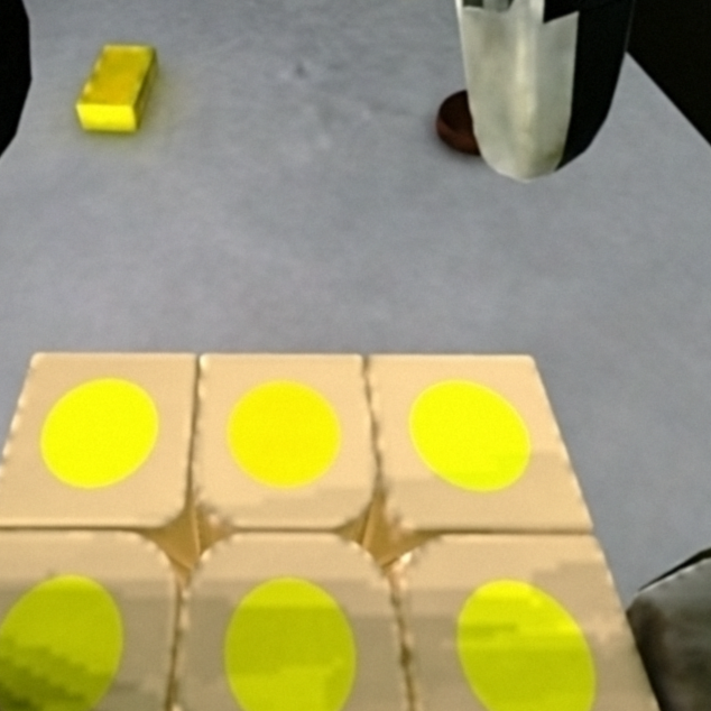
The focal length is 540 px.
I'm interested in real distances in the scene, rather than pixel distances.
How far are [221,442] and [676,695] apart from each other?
63 mm

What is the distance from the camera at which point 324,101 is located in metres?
0.286

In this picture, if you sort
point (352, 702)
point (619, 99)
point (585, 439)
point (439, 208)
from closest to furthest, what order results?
point (352, 702), point (585, 439), point (439, 208), point (619, 99)

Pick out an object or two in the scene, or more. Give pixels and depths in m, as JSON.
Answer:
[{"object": "yellow rectangular block", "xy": [128, 97], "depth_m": 0.243}]

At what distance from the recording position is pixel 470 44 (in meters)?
0.084

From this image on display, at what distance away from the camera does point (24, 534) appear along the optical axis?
7.3cm

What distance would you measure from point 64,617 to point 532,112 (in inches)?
3.78

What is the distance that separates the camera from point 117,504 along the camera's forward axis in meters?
0.078

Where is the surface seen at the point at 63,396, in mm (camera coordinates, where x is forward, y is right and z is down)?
(84, -50, 6)

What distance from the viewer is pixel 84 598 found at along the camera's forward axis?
0.232 feet

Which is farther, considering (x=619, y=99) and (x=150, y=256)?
(x=619, y=99)

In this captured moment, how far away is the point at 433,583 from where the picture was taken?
0.265 ft

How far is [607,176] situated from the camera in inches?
11.00

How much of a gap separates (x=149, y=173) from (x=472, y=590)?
228 mm

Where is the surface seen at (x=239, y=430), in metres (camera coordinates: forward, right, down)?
(0.087, -0.020, 0.011)

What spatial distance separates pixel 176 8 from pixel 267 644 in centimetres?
38.8

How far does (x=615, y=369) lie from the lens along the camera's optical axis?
0.219m

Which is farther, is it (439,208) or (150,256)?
(439,208)
